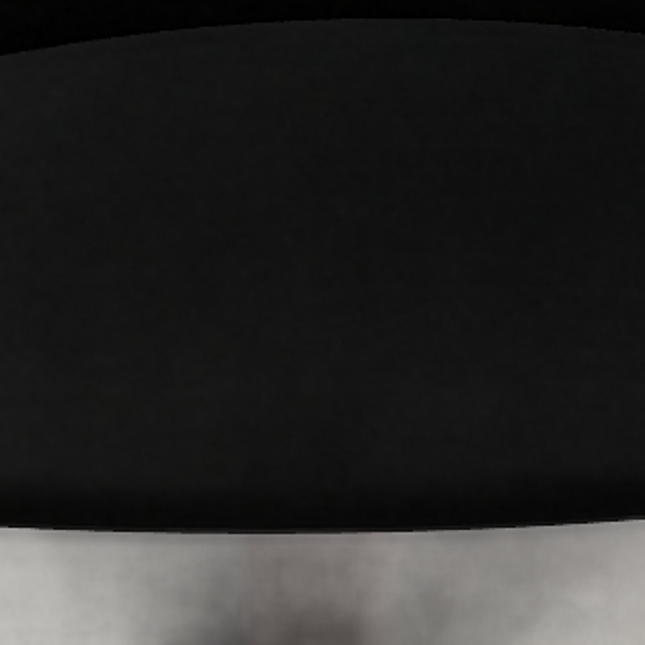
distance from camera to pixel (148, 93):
11 cm
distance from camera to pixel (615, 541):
10 cm
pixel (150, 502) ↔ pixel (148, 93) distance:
7 cm
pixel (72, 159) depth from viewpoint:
11 cm
